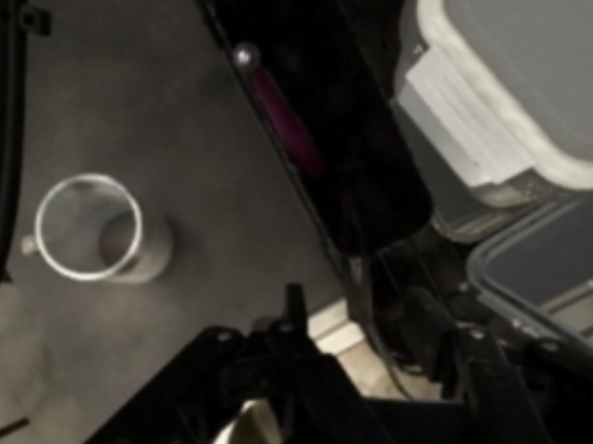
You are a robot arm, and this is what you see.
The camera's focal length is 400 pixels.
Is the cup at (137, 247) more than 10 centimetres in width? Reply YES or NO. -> NO
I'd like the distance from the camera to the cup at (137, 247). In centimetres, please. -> 27.1 centimetres
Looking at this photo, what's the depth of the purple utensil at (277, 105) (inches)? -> 7.2 inches
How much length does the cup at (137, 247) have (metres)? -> 0.104 metres
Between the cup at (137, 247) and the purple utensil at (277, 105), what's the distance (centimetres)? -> 14.1 centimetres
